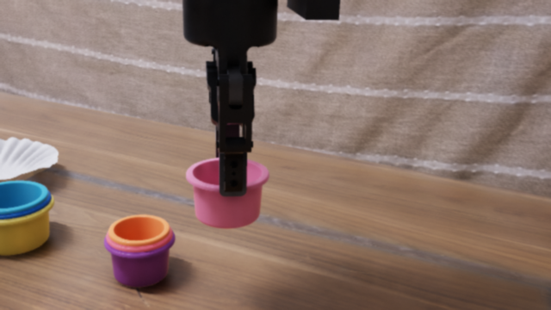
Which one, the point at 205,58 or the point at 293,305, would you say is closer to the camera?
the point at 293,305

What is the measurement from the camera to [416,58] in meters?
0.84

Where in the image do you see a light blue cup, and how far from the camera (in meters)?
(25, 200), 0.636 meters

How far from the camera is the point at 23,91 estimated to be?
45.42 inches

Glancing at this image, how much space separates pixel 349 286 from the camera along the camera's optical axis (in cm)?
57.2

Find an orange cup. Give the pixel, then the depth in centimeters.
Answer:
(137, 228), 57.9 centimeters

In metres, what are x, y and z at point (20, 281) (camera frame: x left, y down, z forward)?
(0.249, 0.123, 0.549)

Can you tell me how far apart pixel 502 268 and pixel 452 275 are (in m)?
0.06

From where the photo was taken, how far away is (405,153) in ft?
2.92

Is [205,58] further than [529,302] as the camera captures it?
Yes

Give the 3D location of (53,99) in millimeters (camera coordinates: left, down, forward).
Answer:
(444, -111, 1127)

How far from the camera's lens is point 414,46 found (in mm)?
835

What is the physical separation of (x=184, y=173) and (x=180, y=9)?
1.056 ft

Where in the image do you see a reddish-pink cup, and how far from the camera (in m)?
[130,249], 0.526 m

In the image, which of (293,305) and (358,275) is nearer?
(293,305)

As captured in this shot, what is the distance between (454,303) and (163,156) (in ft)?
1.64

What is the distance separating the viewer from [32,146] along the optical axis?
31.80 inches

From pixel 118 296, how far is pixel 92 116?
583 mm

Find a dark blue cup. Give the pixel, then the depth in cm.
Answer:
(12, 215), 56.8 cm

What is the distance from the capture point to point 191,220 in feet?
2.25

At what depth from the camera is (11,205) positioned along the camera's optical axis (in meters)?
0.64
